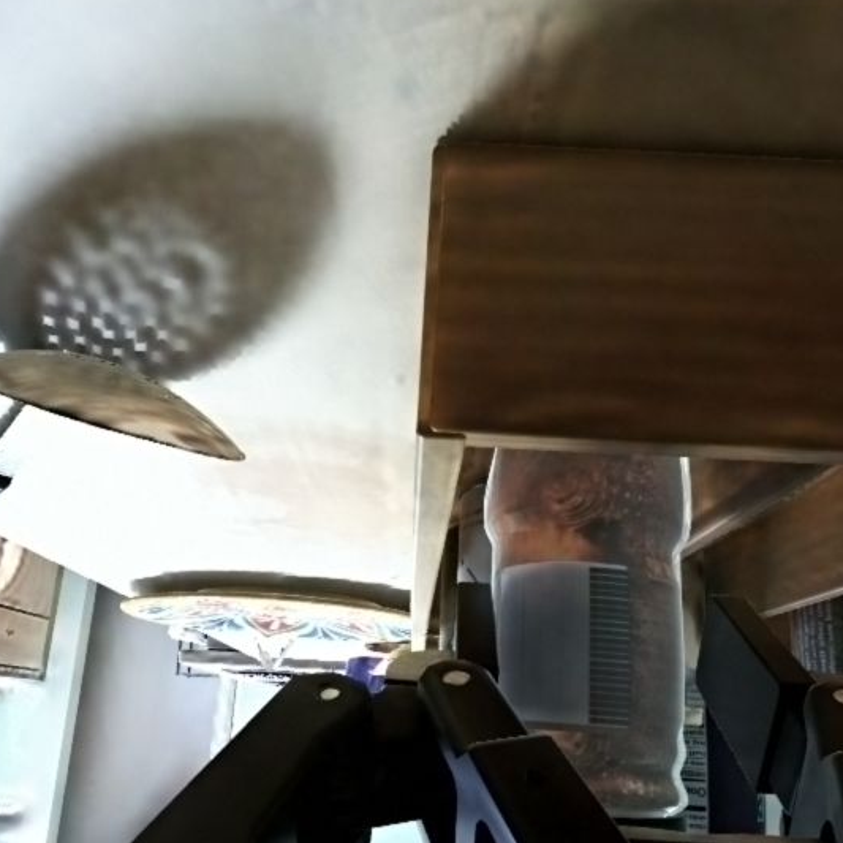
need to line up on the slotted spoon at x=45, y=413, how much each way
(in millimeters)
left by 159, up by 27

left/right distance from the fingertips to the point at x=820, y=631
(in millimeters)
right by 106

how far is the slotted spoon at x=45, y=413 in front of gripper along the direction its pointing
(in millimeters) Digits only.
87

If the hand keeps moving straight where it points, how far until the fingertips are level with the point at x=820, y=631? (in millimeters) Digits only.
112

